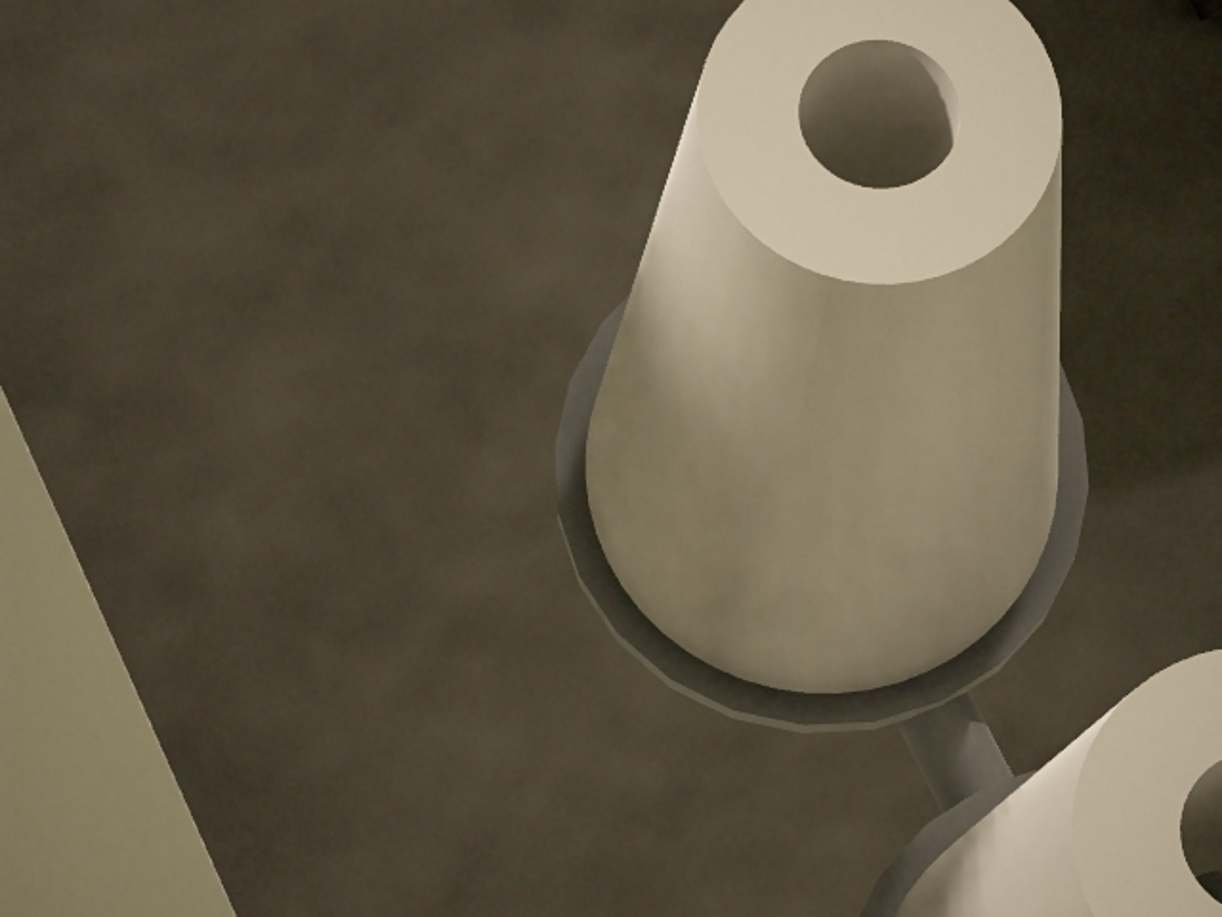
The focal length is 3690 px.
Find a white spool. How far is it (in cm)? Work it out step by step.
Pixel: (816, 472)
Edge pixels: (614, 343), (1059, 348)
Size in the image = √((1059 - 614)² + (348 - 343)²) = 445 px
True size ≈ 5.2 cm
Depth = focal length · true size / size in the image = 3690 · 5.2 / 445 = 43.1 cm
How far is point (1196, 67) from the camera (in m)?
1.542
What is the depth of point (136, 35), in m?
1.548
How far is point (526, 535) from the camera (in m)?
1.478
